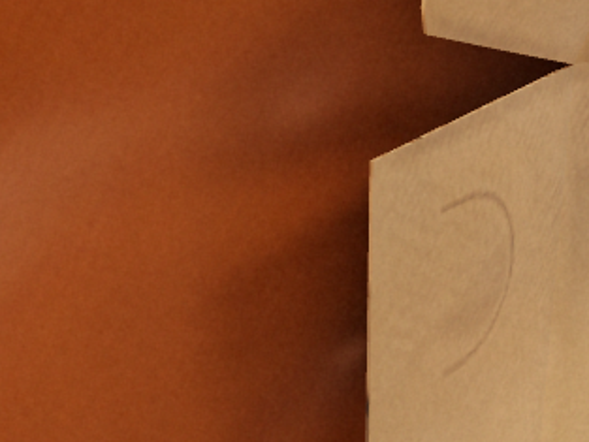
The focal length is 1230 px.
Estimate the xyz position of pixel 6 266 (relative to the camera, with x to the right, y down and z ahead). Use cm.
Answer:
(-2.4, 0.4, 10.6)

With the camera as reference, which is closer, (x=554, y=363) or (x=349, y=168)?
(x=349, y=168)

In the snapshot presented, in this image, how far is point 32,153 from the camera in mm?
105

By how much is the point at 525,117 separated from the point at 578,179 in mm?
17

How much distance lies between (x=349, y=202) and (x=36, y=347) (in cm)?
3.7

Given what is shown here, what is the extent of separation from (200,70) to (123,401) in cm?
3.2

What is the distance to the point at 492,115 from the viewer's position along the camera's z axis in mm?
125

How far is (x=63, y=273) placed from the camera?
0.359ft

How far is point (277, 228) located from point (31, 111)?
0.099 ft

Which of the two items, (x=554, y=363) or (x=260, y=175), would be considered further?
(x=554, y=363)

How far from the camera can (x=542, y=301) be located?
5.69 inches

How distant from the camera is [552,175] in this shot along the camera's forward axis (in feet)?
0.46

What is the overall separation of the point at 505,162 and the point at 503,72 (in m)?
0.01

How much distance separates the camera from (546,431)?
0.15 m

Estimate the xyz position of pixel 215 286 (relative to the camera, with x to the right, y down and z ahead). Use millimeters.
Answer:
(-8, 6, 121)

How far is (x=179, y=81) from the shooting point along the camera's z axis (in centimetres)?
11.2

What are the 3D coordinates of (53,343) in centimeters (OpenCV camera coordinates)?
(-2.1, 1.1, 11.0)

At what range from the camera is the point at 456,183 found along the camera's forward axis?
0.401 ft

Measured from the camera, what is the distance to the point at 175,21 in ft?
0.36

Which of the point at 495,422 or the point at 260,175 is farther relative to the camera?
the point at 495,422
